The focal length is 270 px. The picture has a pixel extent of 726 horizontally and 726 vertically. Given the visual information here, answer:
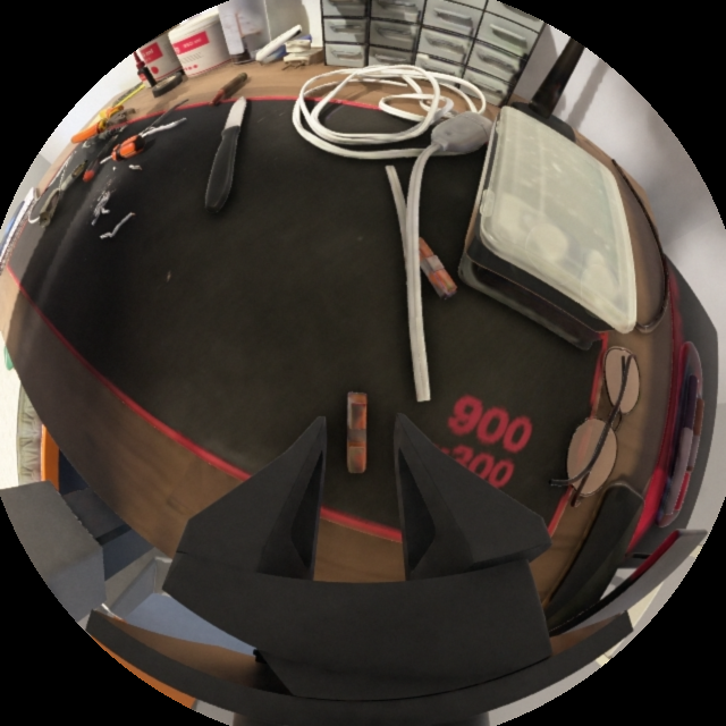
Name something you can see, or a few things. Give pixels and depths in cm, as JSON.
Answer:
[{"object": "orange wire connector", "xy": [355, 450], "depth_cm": 11.9}, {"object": "round eyeglasses", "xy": [590, 466], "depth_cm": 11.6}, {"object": "white cord", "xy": [470, 128], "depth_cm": 13.1}, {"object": "plastic parts box", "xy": [563, 217], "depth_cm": 9.6}, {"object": "knife", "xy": [228, 149], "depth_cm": 13.8}, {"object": "coiled white cable", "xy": [436, 120], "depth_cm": 14.1}]

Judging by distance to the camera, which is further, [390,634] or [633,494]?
[633,494]

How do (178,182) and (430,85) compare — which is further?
(430,85)

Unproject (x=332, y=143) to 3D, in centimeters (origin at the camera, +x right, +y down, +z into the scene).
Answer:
(-2.3, -16.4, 15.1)

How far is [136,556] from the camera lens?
0.272 metres

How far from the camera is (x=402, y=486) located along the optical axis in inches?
3.65

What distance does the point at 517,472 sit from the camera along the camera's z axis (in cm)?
12.7

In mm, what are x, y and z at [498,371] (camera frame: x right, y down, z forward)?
(75, 5, 134)

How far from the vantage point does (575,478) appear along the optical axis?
0.388ft

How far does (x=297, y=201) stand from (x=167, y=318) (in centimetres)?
11.0

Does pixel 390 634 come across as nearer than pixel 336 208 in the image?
Yes

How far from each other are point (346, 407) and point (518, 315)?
0.113 m

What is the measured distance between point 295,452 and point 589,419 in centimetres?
17.5

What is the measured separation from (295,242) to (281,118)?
0.489ft

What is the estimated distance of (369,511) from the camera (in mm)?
123

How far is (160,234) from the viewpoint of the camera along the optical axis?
0.140 metres

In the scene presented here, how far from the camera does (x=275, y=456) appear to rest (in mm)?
126

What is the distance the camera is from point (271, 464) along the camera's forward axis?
0.068 m
